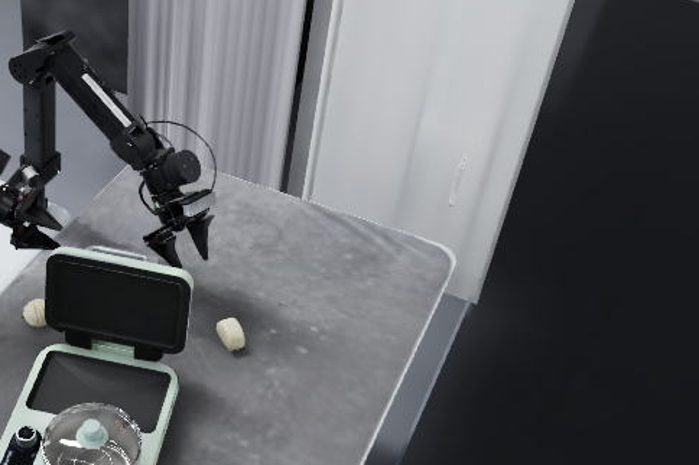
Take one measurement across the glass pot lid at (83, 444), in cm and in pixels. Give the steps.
Real span ≈ 15.5 cm
Edges: (41, 444), (141, 444)
Span in pixels = 141 - 41 = 100 px
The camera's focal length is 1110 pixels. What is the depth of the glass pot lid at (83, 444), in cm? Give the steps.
Distance = focal length * real span / span in pixels = 1110 * 15.5 / 100 = 172.1 cm
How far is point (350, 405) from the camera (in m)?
2.032
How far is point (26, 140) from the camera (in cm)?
219.6
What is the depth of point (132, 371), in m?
1.988
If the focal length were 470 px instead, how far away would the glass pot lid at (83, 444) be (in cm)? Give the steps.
Distance = focal length * real span / span in pixels = 470 * 15.5 / 100 = 72.8 cm
